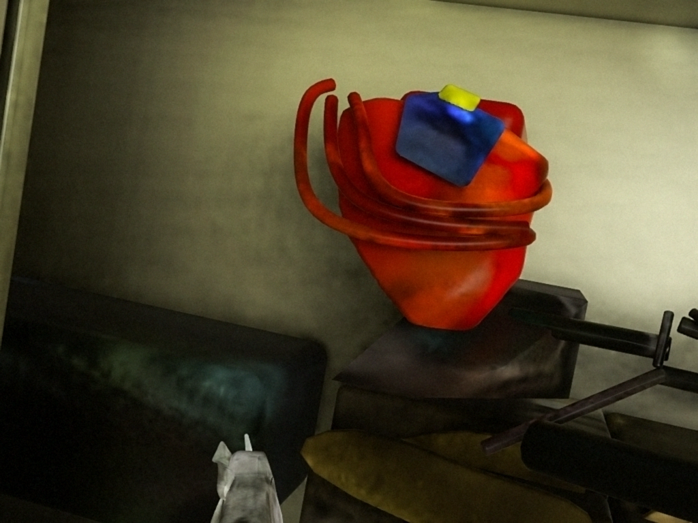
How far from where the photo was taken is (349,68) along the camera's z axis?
0.440 meters

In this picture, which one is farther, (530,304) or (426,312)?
(530,304)

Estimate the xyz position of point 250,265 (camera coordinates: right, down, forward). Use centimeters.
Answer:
(-5.8, 0.3, 45.9)

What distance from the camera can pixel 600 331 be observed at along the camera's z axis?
0.316 meters

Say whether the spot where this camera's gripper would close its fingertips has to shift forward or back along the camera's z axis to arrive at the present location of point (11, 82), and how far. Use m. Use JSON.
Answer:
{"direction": "back", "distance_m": 0.026}

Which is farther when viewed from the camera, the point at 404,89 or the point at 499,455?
the point at 404,89

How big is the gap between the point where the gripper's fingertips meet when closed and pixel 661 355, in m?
0.161

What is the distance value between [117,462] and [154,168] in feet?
0.631

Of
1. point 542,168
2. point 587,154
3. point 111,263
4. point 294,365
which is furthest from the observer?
point 111,263

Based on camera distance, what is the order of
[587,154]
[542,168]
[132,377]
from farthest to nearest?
[587,154], [132,377], [542,168]

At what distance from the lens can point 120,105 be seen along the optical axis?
47.6 cm

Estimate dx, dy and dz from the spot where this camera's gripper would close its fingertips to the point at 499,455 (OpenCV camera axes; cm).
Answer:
(3.6, 3.4, 15.2)

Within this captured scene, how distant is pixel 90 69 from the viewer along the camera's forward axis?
48.0 centimetres

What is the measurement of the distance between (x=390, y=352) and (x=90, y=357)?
14.0 cm

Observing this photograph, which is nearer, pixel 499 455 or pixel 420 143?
pixel 420 143

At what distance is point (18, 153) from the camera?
0.153m

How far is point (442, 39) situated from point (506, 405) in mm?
202

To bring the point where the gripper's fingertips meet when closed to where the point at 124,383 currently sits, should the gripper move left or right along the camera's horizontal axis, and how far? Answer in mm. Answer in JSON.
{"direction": "left", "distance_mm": 129}

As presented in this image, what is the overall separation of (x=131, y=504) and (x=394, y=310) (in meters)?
0.174

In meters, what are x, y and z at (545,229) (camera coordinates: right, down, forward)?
(0.106, -0.017, 0.417)

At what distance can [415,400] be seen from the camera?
34.5cm

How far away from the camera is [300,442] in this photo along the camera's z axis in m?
0.416

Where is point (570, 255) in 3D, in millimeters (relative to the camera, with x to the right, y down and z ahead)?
(118, -3, 415)

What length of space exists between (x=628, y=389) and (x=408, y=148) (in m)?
0.126

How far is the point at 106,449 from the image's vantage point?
350mm

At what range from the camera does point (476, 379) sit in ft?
0.990

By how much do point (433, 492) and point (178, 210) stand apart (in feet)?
0.810
